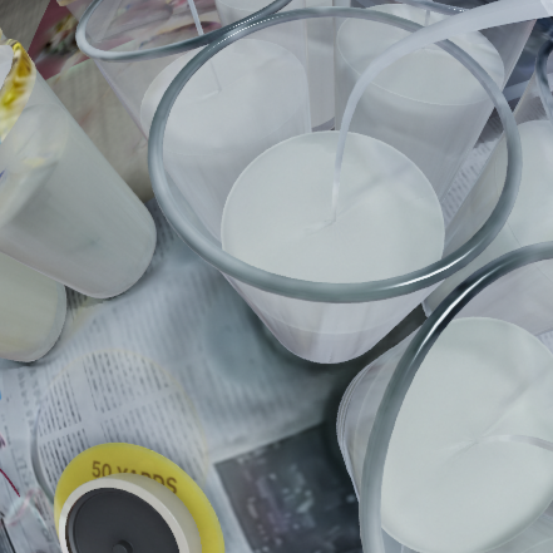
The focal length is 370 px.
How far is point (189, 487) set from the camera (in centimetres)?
18.3

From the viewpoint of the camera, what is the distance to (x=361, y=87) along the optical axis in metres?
0.050

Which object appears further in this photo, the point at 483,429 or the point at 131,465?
the point at 131,465

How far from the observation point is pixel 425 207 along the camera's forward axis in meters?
0.116

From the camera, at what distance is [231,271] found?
0.061 meters

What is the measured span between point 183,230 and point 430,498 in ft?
0.313

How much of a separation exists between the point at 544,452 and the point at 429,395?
45mm

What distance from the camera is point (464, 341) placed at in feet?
0.326

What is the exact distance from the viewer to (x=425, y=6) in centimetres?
8.0

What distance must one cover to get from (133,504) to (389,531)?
5.78 inches

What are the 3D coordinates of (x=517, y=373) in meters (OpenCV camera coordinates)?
(0.073, 0.029, 0.094)

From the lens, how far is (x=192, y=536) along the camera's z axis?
0.162 metres

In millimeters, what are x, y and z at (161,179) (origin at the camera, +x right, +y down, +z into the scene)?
(-22, -19, 68)

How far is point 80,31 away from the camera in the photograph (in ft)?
0.310

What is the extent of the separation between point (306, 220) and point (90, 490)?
18.5cm

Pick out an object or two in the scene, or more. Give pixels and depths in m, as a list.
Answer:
- wrapped candle (67,220): 0.152 m
- white candle (489,410): 0.092 m

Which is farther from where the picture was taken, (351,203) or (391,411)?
(351,203)

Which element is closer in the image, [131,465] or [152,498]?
[152,498]
